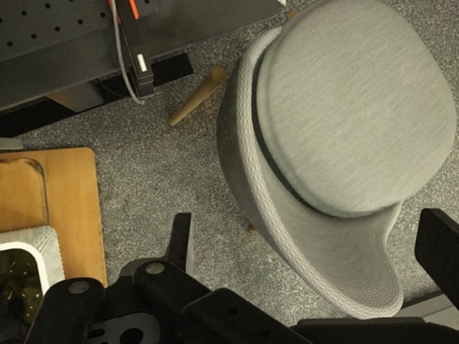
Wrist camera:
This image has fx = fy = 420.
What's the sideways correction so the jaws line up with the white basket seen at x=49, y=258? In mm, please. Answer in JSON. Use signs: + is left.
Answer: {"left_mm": 225}
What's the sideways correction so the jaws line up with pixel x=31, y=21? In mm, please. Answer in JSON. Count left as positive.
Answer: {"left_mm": 227}
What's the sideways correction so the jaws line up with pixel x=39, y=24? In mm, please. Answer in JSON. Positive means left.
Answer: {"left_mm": 220}
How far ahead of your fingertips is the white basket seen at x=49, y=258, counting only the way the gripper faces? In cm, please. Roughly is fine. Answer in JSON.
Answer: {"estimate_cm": 27}
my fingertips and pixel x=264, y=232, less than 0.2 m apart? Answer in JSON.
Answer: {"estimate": false}
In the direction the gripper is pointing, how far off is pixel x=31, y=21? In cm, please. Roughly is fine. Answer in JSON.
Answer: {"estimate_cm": 33}
